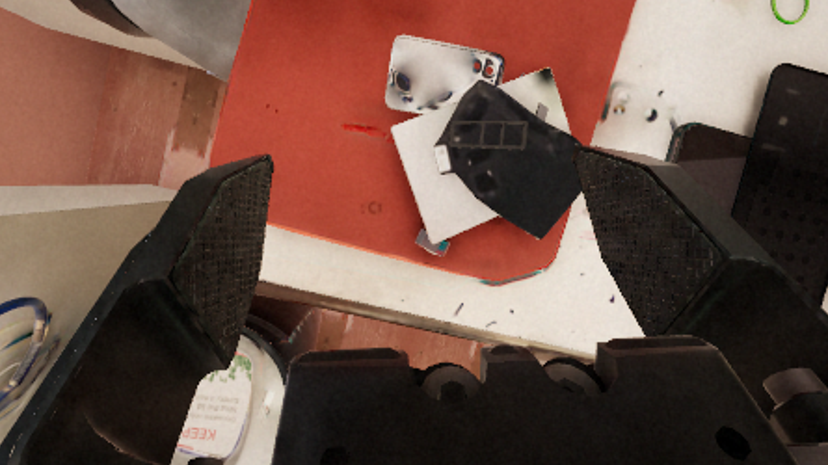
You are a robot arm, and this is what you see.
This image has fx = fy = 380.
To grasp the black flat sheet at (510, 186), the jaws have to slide right.
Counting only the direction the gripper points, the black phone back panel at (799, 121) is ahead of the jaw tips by 102 mm.
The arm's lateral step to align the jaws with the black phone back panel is 230 mm to the right.
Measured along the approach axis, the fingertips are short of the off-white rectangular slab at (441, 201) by 59 mm.
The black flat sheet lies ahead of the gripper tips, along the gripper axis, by 61 mm.
